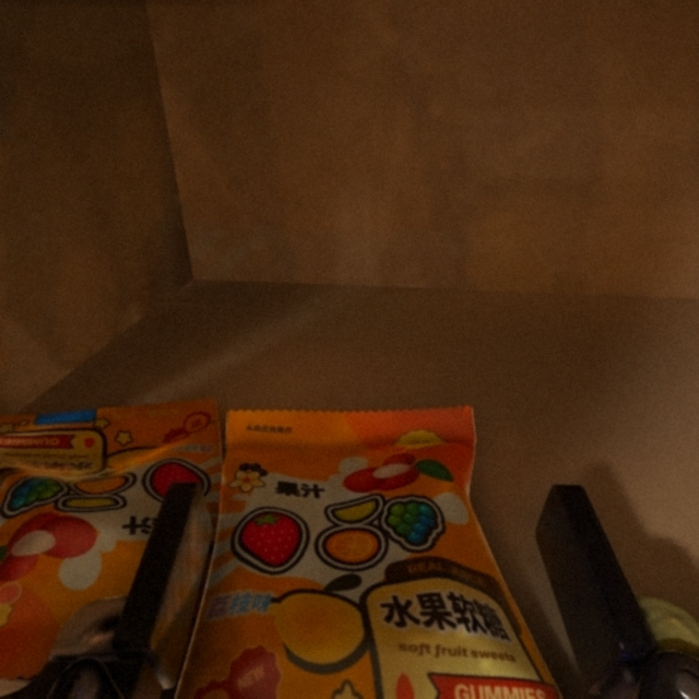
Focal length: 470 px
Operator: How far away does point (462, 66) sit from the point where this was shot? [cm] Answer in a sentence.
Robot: Its depth is about 29.0 cm.
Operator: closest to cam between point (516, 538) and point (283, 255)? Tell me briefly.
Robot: Closer: point (516, 538)
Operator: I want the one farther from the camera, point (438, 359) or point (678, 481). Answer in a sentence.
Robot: My answer is point (438, 359).
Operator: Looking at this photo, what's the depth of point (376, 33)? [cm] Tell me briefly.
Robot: Approximately 28.9 cm.
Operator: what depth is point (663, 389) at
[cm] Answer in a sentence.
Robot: Point (663, 389) sits about 23.0 cm away.
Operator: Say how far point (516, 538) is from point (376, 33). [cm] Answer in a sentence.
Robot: The distance is about 29.0 cm.
